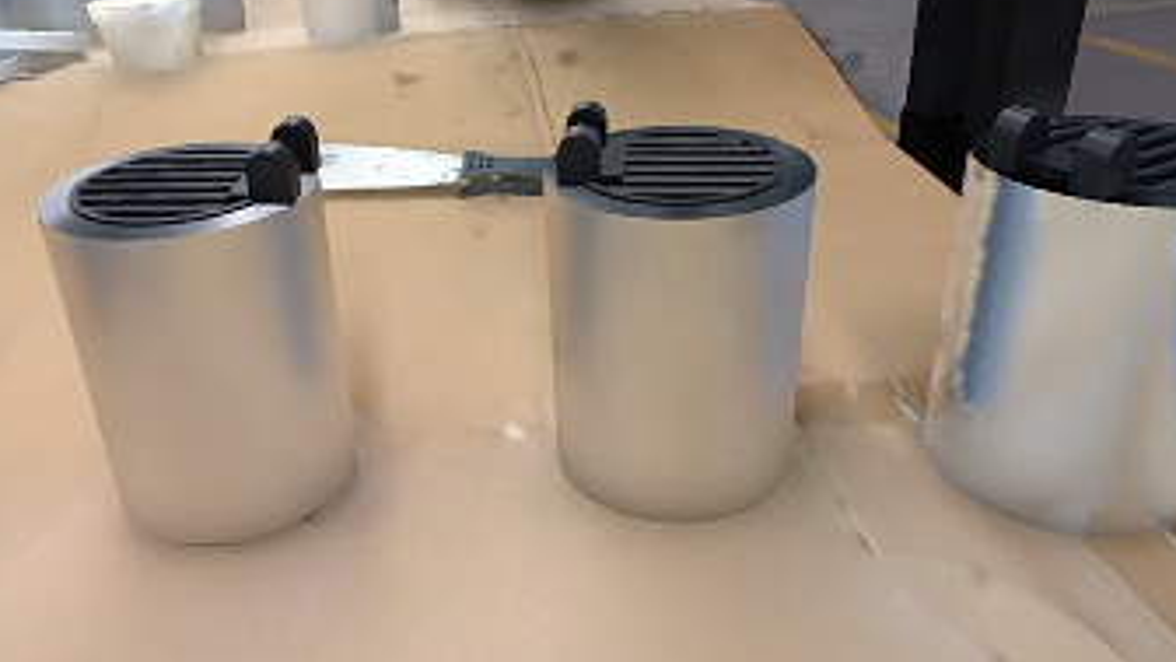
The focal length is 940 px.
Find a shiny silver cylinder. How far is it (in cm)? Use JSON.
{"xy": [1055, 236], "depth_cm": 25.6}
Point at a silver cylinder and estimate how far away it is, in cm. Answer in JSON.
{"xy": [635, 313], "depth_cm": 27.2}
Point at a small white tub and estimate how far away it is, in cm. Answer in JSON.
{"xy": [131, 36], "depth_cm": 64.2}
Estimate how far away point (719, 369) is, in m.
0.28
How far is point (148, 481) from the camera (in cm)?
29.6
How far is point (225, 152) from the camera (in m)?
0.32
